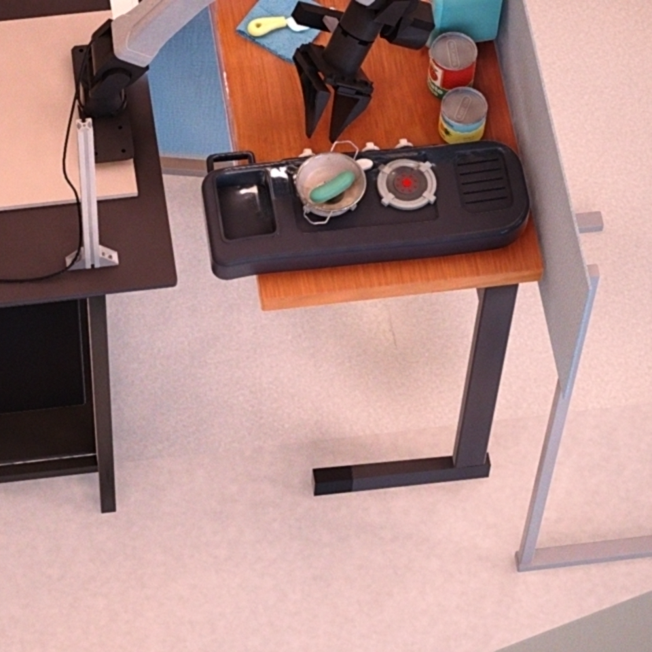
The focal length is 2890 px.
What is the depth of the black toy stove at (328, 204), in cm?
404.6
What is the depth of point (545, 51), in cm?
508.5
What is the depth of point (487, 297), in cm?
415.3
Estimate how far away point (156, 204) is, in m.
4.075
